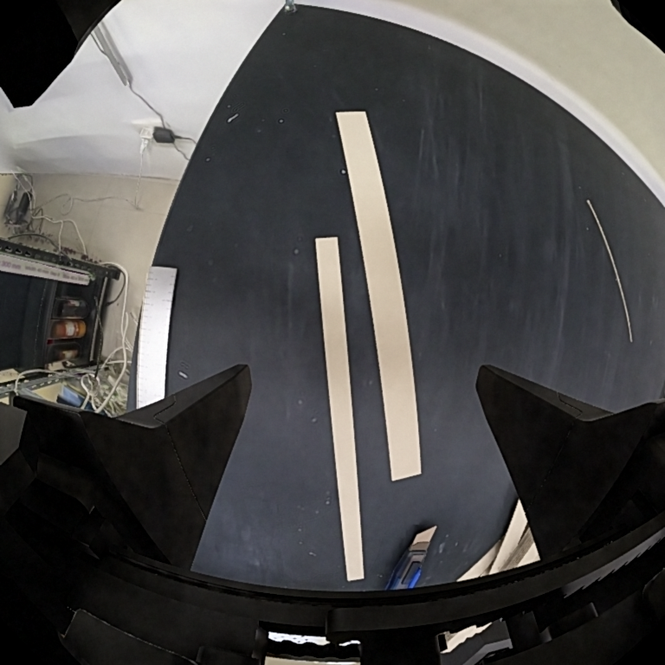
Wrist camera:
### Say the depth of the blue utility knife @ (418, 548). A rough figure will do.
Estimated at 23 cm.

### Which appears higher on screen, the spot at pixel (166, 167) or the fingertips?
The spot at pixel (166, 167) is higher in the frame.

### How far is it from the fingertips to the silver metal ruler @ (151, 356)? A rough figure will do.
It's 19 cm.

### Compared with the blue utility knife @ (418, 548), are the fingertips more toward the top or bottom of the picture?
The fingertips are nearer the top of the picture than the blue utility knife @ (418, 548).

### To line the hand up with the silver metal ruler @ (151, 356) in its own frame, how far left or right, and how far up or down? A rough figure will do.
Move the gripper 16 cm left and 4 cm down.

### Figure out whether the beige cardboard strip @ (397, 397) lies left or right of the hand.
Right.

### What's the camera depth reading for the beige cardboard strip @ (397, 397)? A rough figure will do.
Its depth is about 23 cm.

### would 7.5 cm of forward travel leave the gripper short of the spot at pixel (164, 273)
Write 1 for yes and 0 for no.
1

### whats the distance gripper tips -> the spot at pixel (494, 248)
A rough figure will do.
About 21 cm straight-line.

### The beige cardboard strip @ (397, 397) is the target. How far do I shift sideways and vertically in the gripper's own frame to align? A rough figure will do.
Move 4 cm right and 7 cm down.

